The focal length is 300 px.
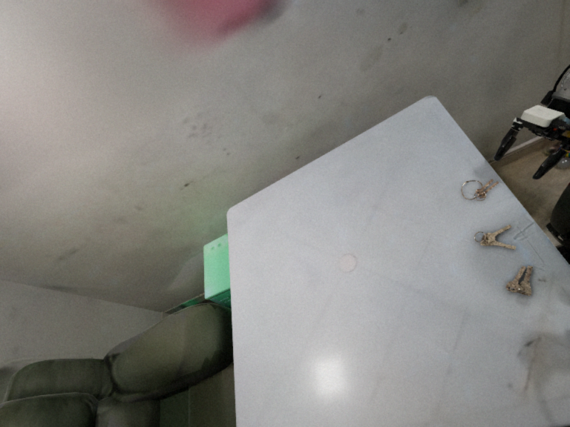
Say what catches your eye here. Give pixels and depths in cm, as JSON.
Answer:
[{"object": "keys", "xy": [525, 286], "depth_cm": 57.4}]

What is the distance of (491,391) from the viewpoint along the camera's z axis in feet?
1.763

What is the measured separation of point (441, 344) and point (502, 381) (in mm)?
106

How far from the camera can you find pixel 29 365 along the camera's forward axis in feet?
4.015

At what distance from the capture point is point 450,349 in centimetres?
59.5

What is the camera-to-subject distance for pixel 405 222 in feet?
2.482

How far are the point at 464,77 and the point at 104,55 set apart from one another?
106.7 centimetres

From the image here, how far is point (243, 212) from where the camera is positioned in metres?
1.095

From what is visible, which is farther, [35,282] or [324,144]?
[35,282]

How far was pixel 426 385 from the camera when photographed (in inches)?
23.23

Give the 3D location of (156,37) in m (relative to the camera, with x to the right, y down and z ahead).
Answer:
(-0.311, -0.429, 0.739)

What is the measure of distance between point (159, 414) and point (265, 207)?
1.042 m

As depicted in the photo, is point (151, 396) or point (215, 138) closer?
point (215, 138)

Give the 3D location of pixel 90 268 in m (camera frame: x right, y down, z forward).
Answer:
(-0.950, 0.271, 1.488)

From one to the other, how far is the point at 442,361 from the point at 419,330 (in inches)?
2.64

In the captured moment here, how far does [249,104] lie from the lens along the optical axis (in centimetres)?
93.7

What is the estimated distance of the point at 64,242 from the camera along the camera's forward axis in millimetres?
1287

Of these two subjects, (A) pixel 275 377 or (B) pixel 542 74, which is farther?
(B) pixel 542 74
